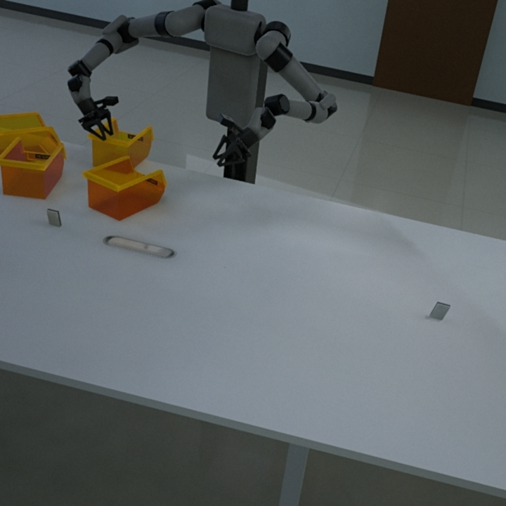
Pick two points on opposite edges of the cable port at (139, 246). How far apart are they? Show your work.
Actual size ≈ 23.1 cm
Opposite edges: (103, 238), (176, 255)
Size in the image = √((176 - 103)² + (255 - 238)²) = 75 px
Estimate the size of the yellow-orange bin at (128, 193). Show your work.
Actual size ≈ 25.1 cm
Opposite edges: (88, 201), (163, 173)
Size in the image = √((163 - 88)² + (201 - 173)²) = 80 px
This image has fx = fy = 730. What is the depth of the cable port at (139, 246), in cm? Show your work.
Depth = focal length × actual size / size in the image = 730 × 23.1 / 75 = 224.8 cm
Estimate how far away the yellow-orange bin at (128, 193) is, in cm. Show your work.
Depth = focal length × actual size / size in the image = 730 × 25.1 / 80 = 229.0 cm
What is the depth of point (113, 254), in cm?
211.8
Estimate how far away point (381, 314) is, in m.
2.063
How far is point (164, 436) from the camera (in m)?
2.559
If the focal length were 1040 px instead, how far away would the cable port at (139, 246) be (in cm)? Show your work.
Depth = focal length × actual size / size in the image = 1040 × 23.1 / 75 = 320.3 cm
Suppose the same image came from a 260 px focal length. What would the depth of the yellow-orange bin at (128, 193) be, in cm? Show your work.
Depth = focal length × actual size / size in the image = 260 × 25.1 / 80 = 81.6 cm
